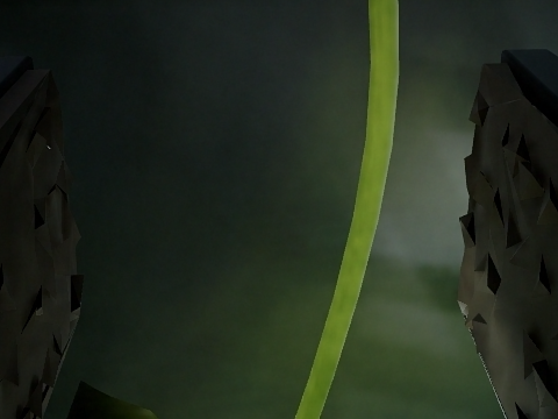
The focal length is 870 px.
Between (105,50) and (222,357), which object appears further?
(222,357)

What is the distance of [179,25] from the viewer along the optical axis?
0.296 m

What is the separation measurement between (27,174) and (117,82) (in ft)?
0.811

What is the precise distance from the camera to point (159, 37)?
11.74 inches

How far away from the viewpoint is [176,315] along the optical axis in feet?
1.078

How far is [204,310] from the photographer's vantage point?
0.326 metres

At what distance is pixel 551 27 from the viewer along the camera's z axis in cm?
27.3

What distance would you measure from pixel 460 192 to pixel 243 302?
8.9cm

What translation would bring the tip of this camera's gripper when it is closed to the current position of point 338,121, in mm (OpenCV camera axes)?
(21, -28, 214)

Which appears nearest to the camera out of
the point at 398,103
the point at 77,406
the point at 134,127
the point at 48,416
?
the point at 77,406

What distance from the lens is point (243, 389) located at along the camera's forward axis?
332mm

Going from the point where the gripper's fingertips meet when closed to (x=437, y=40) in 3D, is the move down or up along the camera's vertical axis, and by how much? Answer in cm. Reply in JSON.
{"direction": "up", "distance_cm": 5.3}

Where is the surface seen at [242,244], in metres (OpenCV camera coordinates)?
(-0.013, 0.013, 0.315)

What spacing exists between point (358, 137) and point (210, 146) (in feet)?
0.171

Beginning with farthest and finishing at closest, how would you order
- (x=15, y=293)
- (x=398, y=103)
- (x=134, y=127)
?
(x=134, y=127) > (x=398, y=103) > (x=15, y=293)

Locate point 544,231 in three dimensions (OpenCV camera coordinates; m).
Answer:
(0.018, 0.001, 0.059)

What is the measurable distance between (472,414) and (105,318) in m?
0.142

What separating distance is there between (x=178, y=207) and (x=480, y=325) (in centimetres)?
24.7

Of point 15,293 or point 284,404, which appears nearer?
point 15,293

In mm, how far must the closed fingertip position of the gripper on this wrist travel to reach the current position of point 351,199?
223

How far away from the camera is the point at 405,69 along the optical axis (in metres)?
0.285

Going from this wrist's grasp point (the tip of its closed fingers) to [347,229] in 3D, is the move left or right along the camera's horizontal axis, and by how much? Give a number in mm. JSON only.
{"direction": "right", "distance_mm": 25}

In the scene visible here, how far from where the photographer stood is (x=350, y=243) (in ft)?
0.417

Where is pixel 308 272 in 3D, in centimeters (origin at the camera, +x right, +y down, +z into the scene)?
(1.1, 2.3, 31.3)

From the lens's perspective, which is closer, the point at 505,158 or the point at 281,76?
the point at 505,158

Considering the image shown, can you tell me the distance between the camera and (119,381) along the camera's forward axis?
0.342 m
